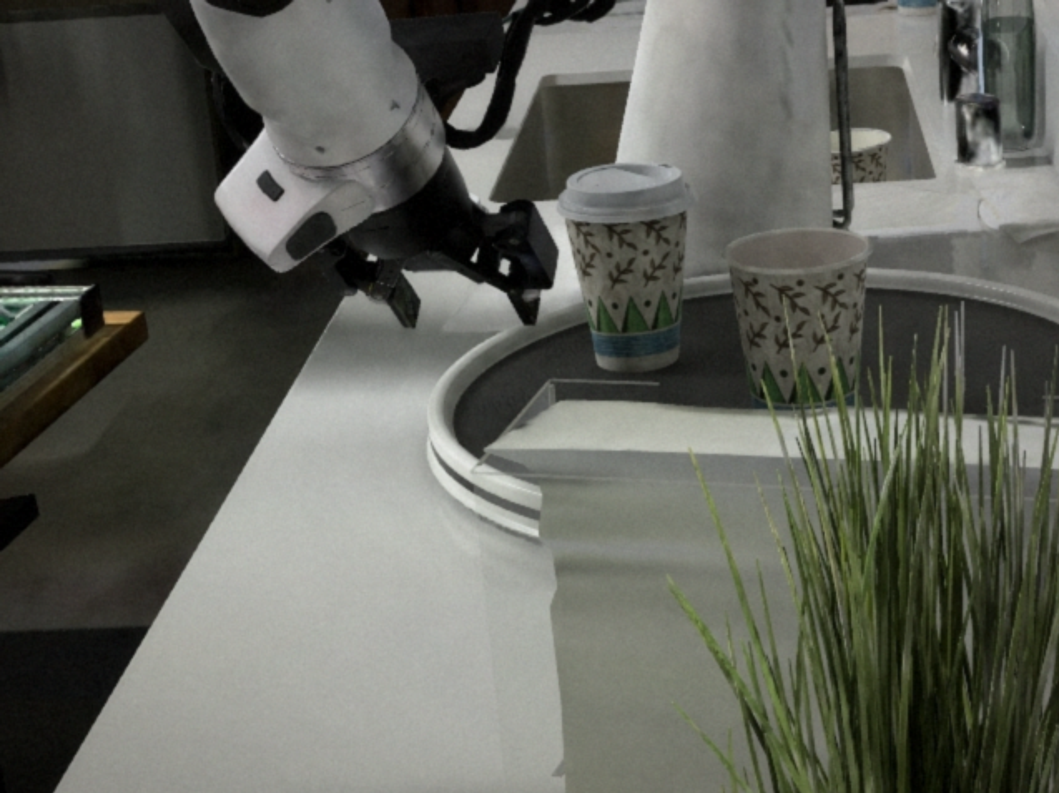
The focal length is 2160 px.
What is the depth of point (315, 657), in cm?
110.9
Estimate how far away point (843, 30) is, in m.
1.61
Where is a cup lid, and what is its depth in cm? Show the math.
Pixel: (640, 185)
Endpoints: (560, 192), (694, 192)
Apparent size = 694 − 560 = 134 px
Actual size ≈ 8.9 cm
Depth = focal length × actual size ÷ apparent size = 2160 × 8.9 ÷ 134 = 143.5 cm
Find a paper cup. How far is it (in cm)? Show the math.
Pixel: (617, 278)
Endpoints: (583, 296), (683, 289)
Apparent size = √((683 − 583)² + (296 − 289)²) = 100 px
Actual size ≈ 6.5 cm
Depth = focal length × actual size ÷ apparent size = 2160 × 6.5 ÷ 100 = 140.4 cm
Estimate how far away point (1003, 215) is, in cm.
176.1
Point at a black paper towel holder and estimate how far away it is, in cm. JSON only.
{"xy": [847, 135], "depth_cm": 159.6}
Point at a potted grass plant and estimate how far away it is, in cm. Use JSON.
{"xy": [1009, 748], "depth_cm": 54.6}
